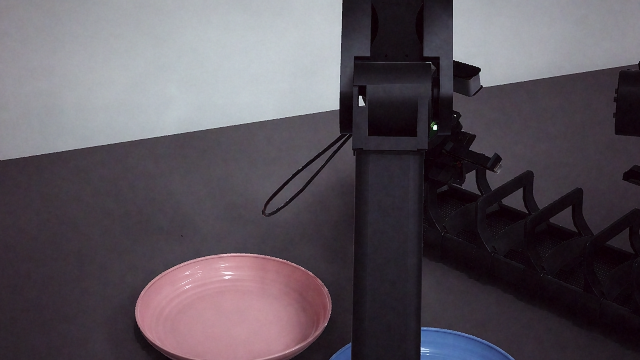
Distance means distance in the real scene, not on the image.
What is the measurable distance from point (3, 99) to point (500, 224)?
0.645 m

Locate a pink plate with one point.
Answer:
[250,327]

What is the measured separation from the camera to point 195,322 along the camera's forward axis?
50.78 inches

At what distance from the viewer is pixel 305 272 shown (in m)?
1.333

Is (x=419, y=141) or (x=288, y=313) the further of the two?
(x=288, y=313)

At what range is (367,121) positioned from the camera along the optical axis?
0.934m

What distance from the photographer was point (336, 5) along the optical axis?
1.700 m

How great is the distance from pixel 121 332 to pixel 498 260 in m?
0.401

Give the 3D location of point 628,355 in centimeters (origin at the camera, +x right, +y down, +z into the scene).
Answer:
(30.7, 17.4, 125.2)

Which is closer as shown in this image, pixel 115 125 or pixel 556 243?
pixel 556 243

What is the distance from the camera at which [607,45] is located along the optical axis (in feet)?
6.201

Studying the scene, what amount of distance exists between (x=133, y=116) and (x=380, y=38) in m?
0.748

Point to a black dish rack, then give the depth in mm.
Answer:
(502, 240), 1361 mm

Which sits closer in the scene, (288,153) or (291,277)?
(291,277)

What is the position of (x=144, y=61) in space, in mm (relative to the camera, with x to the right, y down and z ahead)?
(-228, -154, 1638)

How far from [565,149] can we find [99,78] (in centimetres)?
61.6

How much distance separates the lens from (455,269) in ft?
4.572

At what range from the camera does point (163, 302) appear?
1.314 meters

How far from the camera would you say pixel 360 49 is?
953 millimetres
